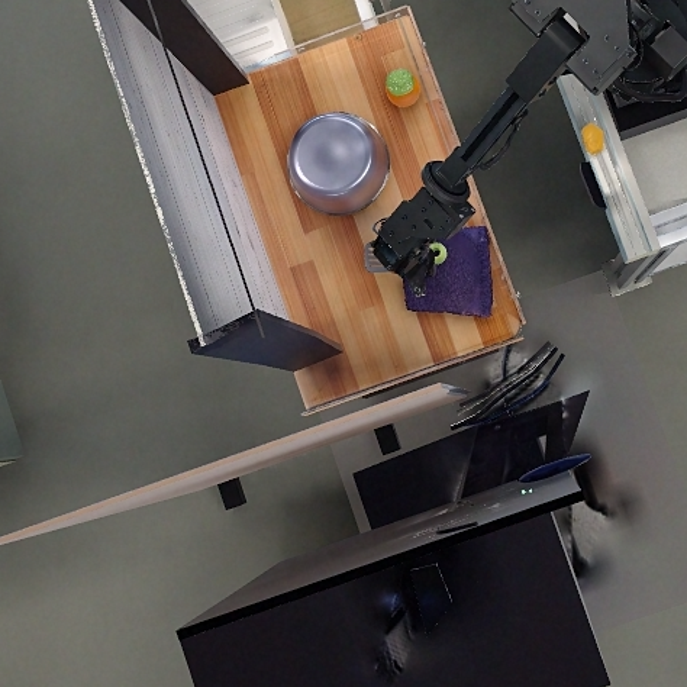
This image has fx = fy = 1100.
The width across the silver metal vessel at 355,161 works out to 0.12 meters.
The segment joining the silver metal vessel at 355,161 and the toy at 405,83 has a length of 0.10 meters.
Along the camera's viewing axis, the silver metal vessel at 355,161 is 1.22 meters out.
